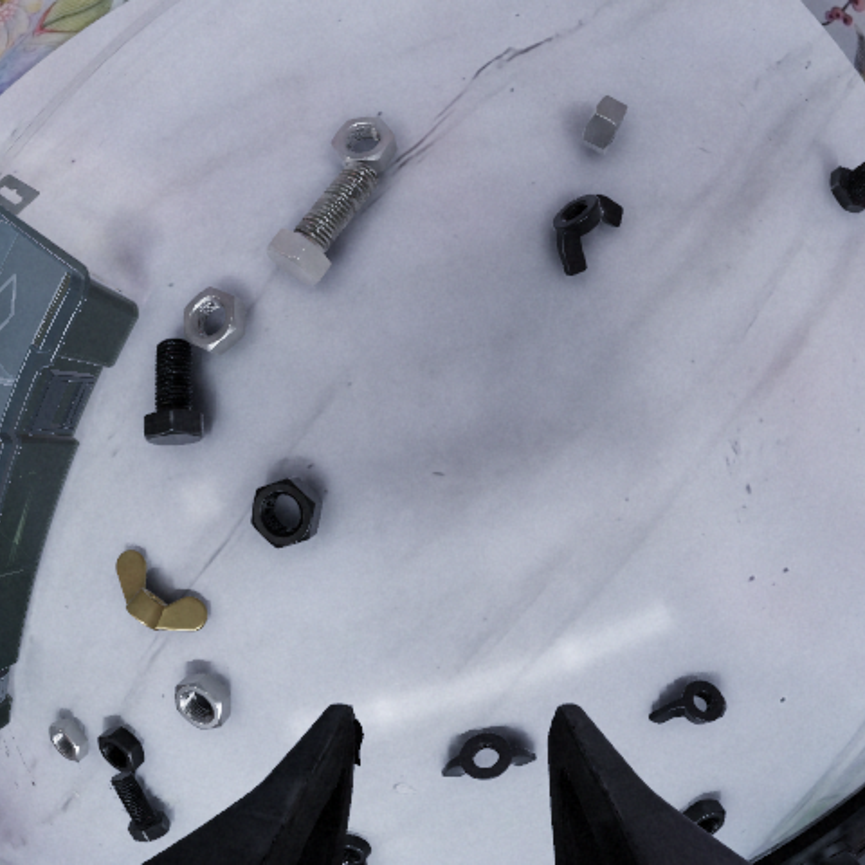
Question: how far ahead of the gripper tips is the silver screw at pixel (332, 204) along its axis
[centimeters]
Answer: ~11.0 centimeters.

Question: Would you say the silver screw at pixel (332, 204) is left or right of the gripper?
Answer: Left.

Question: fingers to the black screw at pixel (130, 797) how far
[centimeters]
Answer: ~22.3 centimeters.

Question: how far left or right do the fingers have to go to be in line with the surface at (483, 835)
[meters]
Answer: Right 0.020 meters.

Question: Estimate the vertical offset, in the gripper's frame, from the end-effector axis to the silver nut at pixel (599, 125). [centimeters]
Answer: Up 16.0 centimeters.

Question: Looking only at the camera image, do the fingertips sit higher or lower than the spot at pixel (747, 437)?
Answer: Lower.

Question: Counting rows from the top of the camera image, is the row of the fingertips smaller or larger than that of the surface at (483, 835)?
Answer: Smaller.

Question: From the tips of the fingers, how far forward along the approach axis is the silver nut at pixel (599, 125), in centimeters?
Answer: ~11.9 centimeters.

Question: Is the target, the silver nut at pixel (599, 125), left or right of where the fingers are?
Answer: Right.

